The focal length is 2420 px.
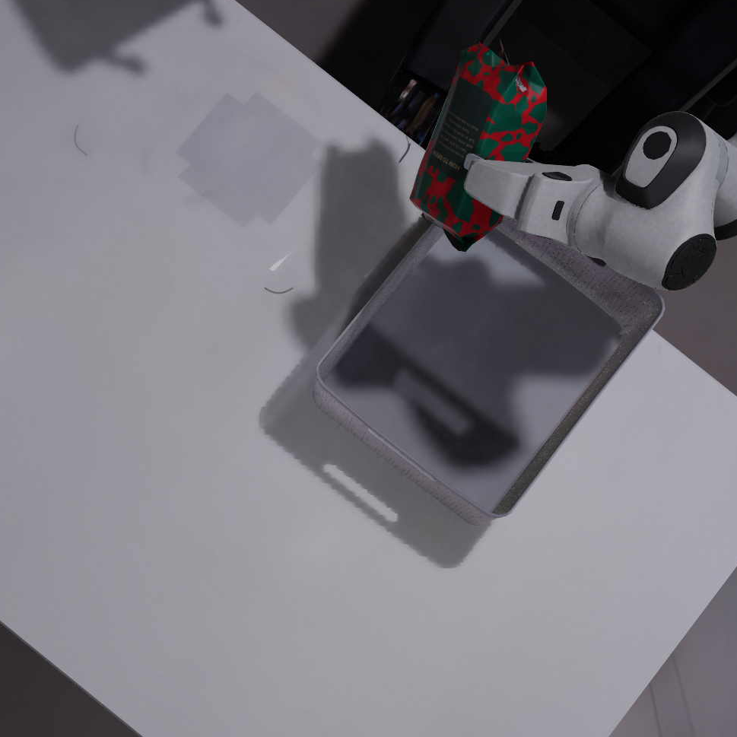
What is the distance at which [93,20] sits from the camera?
9.740 ft

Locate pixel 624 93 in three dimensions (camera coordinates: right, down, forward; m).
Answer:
(0.344, -0.369, 3.248)

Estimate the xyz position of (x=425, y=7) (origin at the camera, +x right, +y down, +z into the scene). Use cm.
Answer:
(9.1, -57.3, 385.2)

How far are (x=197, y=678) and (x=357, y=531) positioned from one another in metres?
0.26

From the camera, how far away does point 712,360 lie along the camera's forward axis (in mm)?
3772

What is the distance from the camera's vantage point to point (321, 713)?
2.80m

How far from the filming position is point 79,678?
9.100ft

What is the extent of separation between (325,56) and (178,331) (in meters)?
1.04

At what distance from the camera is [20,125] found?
2.92 meters

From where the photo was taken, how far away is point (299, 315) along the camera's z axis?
2.91 meters

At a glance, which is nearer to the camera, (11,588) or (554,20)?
(11,588)

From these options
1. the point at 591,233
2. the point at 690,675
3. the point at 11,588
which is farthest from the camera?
the point at 690,675

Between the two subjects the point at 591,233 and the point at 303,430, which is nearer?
the point at 591,233

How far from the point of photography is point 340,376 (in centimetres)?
289.7

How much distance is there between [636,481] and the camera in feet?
9.57

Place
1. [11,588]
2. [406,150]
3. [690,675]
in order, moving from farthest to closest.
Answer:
[690,675], [406,150], [11,588]

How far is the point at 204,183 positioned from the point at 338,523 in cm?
44.5

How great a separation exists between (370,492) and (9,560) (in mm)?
430

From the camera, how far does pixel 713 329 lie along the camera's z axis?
12.417ft

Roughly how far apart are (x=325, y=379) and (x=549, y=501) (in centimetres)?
30.5

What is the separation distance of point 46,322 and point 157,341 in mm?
134

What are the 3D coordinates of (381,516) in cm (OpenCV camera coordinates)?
(1.5, 17.5, 286.6)

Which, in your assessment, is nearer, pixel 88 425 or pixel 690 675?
pixel 88 425
